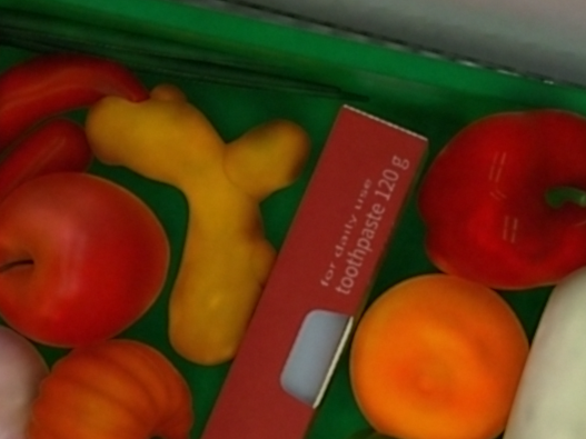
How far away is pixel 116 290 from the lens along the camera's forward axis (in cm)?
98.7

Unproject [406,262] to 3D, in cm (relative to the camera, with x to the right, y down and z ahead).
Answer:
(5.1, 2.0, 105.0)

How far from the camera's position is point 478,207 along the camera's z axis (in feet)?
3.147

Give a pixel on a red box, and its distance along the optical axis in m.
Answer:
[341, 233], 1.005 m

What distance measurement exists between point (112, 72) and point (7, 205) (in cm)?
8.2

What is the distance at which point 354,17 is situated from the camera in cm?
108.2

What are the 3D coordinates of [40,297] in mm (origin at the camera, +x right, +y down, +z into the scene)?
(-107, 33, 985)

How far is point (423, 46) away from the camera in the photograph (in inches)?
43.65

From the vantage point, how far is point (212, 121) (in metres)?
1.062

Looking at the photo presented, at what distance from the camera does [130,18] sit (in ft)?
3.304

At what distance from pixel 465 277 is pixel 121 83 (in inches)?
7.05

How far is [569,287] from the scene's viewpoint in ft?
3.155

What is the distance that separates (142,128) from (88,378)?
119mm

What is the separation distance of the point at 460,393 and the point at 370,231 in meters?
0.083

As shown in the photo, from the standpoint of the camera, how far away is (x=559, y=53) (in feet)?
3.402

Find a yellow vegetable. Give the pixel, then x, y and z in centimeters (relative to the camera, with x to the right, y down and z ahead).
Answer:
[216,282], at (-3.4, 2.8, 102.1)

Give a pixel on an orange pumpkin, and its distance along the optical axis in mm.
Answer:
(97, 403), 978 mm
